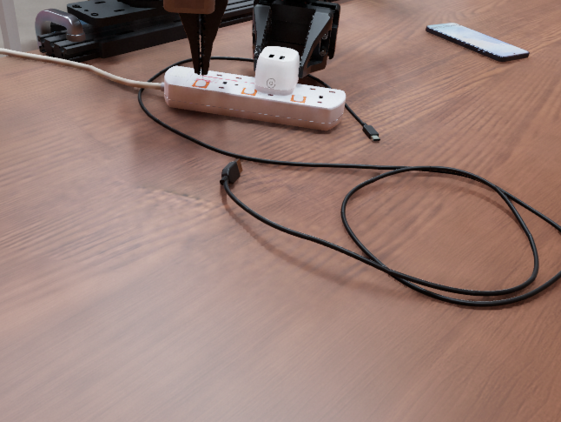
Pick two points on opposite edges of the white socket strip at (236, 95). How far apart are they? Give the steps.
Real size ≈ 20.1 cm
Edges: (160, 84), (343, 112)
Size in pixels = √((343 − 160)² + (112 − 84)²) = 185 px
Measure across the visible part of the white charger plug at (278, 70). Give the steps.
Real size ≈ 4.5 cm
Edges: (256, 67), (297, 74)
Size in pixels = √((297 − 256)² + (74 − 67)²) = 42 px
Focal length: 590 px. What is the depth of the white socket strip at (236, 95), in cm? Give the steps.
Distance from the camera = focal length × real size ÷ size in pixels = 590 × 20.1 ÷ 185 = 64.1 cm
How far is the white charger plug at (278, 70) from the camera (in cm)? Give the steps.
Distance from the camera = focal length × real size ÷ size in pixels = 590 × 4.5 ÷ 42 = 63.2 cm
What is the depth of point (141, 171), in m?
0.545
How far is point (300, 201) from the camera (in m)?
0.531
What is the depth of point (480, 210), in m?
0.548
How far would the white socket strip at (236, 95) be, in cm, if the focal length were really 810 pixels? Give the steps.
Distance from the camera = focal length × real size ÷ size in pixels = 810 × 20.1 ÷ 185 = 88.0 cm
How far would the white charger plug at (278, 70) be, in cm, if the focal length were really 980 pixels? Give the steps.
Distance from the camera = focal length × real size ÷ size in pixels = 980 × 4.5 ÷ 42 = 105.0 cm
